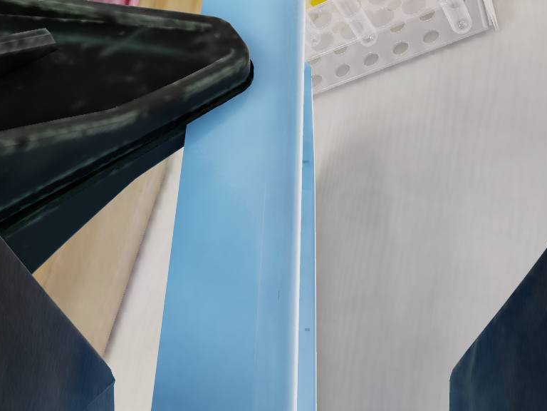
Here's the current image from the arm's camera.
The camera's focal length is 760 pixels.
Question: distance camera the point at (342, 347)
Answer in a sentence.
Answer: The depth of the point at (342, 347) is 37.5 cm.

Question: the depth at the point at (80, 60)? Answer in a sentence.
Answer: From where the picture was taken, the point at (80, 60) is about 13.2 cm away.

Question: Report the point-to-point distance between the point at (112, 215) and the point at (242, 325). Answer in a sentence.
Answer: Measured point to point, the point at (112, 215) and the point at (242, 325) are 36.6 cm apart.

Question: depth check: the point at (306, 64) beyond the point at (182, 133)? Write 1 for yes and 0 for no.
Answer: 1

